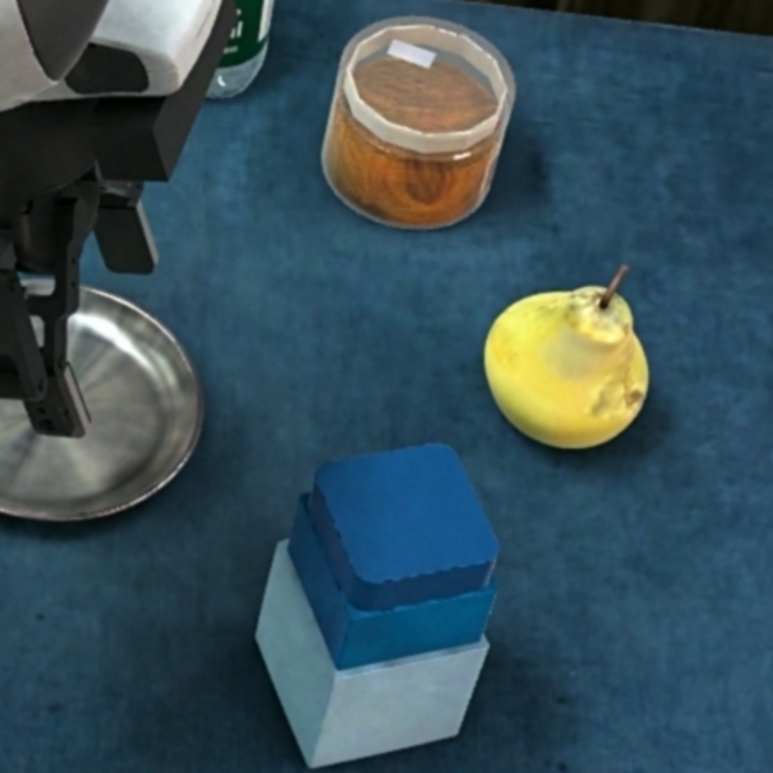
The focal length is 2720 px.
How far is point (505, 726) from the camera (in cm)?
114.4
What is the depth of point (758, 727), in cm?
115.8
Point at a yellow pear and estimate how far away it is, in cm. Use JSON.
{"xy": [589, 345], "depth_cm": 118.8}
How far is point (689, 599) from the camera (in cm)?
119.8
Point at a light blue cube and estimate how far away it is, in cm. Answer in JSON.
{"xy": [389, 712], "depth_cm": 110.3}
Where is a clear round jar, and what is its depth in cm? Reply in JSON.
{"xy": [356, 165], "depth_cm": 130.3}
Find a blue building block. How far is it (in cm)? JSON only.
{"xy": [391, 526], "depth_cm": 104.6}
